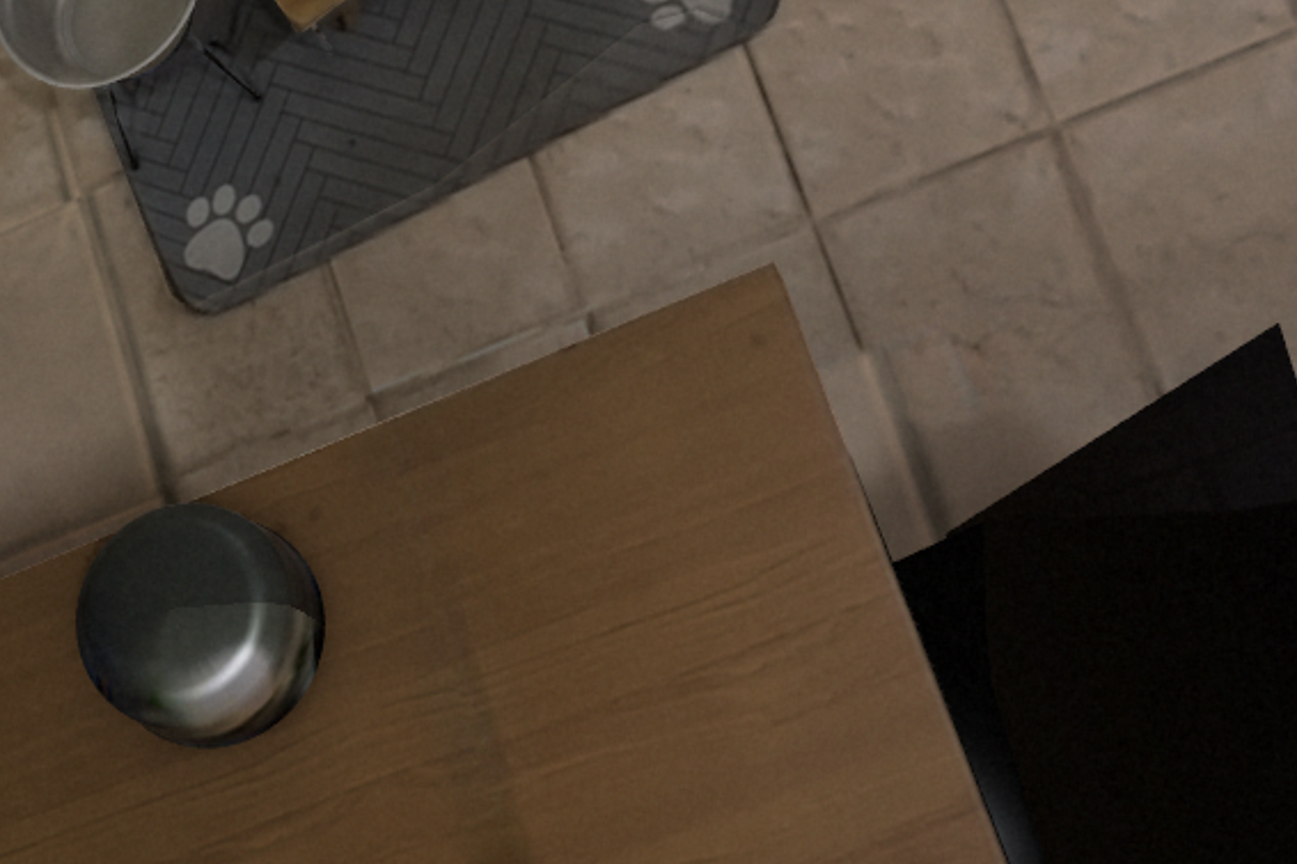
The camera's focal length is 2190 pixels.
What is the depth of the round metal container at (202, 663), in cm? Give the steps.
Actual size ≈ 12.5 cm
Opposite edges: (89, 570), (311, 681)
Size in pixels = sqrt((311 - 89)^2 + (681 - 570)^2) = 248 px
Distance from the camera = focal length * actual size / size in pixels = 2190 * 12.5 / 248 = 110.4 cm
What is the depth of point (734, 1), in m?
1.906
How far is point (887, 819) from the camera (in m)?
1.030
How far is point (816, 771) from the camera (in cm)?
104.3
